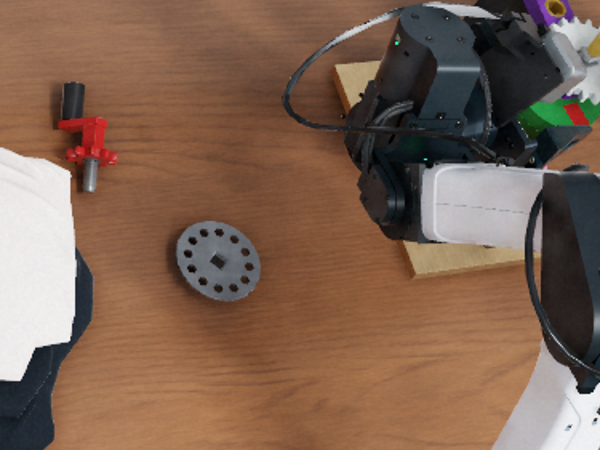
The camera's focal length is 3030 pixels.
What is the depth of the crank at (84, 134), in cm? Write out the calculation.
Actual span ≈ 8.1 cm
Edge pixels: (68, 81), (97, 177)
Apparent span = √((97 − 68)² + (177 − 81)²) = 100 px
Distance = focal length × actual span ÷ apparent span = 3030 × 8.1 ÷ 100 = 245.4 cm
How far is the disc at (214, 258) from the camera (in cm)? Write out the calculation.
Actual span ≈ 6.9 cm
Edge pixels: (185, 229), (249, 293)
Apparent span = √((249 − 185)² + (293 − 229)²) = 91 px
Distance = focal length × actual span ÷ apparent span = 3030 × 6.9 ÷ 91 = 229.7 cm
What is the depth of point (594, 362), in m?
1.935
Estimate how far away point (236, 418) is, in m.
2.269
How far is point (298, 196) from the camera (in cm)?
240.5
